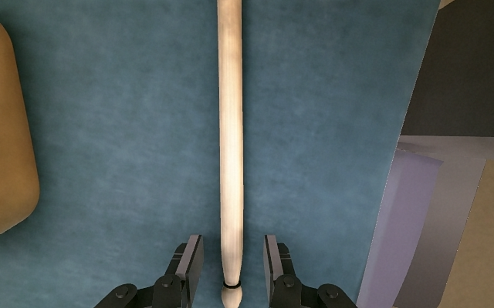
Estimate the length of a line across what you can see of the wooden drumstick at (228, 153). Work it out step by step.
True size: about 1.5 cm
Opposite edges: (220, 154), (242, 153)
Size in the image = sqrt((242 - 220)^2 + (154 - 153)^2) = 22 px
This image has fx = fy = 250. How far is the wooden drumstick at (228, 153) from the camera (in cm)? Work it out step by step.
Distance = focal length * true size / size in the image = 250 * 1.5 / 22 = 17.0 cm
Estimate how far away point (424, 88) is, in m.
0.270
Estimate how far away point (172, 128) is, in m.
0.174
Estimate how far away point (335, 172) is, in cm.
17.4
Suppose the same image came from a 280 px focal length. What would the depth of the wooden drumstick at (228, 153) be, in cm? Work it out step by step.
Distance = focal length * true size / size in the image = 280 * 1.5 / 22 = 19.1 cm
